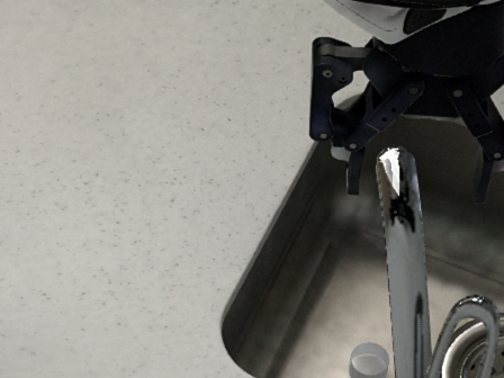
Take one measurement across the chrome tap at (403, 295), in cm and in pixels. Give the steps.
True size ≈ 2.4 cm
Opposite edges: (389, 297), (427, 294)
Size in the image = √((427 − 389)² + (297 − 294)²) = 38 px
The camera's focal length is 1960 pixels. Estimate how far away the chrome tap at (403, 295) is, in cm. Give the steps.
Depth = focal length × true size ÷ size in the image = 1960 × 2.4 ÷ 38 = 123.8 cm
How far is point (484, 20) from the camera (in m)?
1.045
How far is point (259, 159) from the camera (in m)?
1.420
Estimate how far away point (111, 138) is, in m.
1.427
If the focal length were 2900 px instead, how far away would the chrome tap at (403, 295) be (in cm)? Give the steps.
Depth = focal length × true size ÷ size in the image = 2900 × 2.4 ÷ 38 = 183.2 cm
